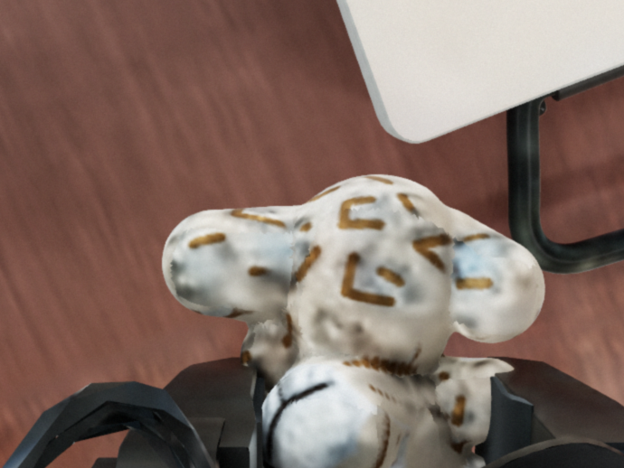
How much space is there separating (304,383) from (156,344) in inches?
6.68

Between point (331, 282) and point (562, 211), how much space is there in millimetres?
169

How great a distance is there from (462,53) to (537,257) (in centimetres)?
8.3

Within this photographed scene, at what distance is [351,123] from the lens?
291 millimetres

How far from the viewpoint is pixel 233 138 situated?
0.291 m

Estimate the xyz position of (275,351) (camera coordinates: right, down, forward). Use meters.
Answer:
(-0.006, 0.019, 0.153)

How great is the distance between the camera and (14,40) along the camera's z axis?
0.286 metres

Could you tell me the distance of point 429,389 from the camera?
150 millimetres

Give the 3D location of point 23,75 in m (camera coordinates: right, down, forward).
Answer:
(-0.086, -0.047, 0.287)

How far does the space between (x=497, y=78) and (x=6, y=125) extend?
0.162 metres

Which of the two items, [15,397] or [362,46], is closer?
[362,46]

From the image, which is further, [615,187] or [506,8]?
[615,187]

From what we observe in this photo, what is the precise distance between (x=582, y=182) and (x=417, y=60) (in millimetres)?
124

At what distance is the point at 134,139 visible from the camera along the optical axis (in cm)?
29.0

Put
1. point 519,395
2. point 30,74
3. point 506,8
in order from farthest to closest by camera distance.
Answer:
point 30,74, point 506,8, point 519,395

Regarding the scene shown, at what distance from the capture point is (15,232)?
294 millimetres

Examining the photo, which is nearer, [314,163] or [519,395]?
[519,395]

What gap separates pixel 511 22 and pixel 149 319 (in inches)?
6.18

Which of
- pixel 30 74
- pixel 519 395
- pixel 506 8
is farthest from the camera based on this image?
pixel 30 74

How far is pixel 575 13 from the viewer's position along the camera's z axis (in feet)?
0.614

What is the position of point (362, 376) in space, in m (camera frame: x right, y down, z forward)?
(0.007, 0.021, 0.141)

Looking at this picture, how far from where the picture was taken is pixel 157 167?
0.292 metres

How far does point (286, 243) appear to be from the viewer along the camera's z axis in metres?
0.151
